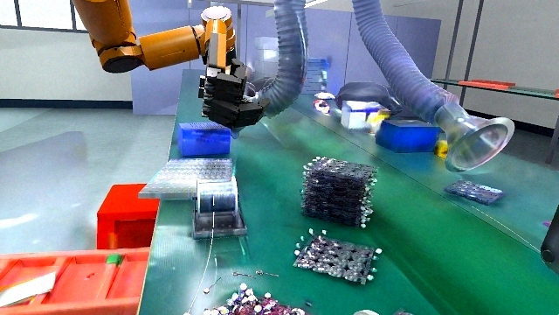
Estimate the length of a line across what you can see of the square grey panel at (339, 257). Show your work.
Physical size ~ 11.9 cm
Endpoints: (295, 246), (369, 265)
Size in the image = sqrt((369 - 295)**2 + (265 - 246)**2) = 76 px
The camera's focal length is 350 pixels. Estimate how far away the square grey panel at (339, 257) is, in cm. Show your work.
Depth = focal length * physical size / size in the image = 350 * 11.9 / 76 = 54.8 cm
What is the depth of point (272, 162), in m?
1.01
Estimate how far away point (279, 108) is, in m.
1.13
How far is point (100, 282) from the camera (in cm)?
91.0
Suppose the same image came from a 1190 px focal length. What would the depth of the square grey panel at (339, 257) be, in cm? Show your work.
Depth = focal length * physical size / size in the image = 1190 * 11.9 / 76 = 186.3 cm
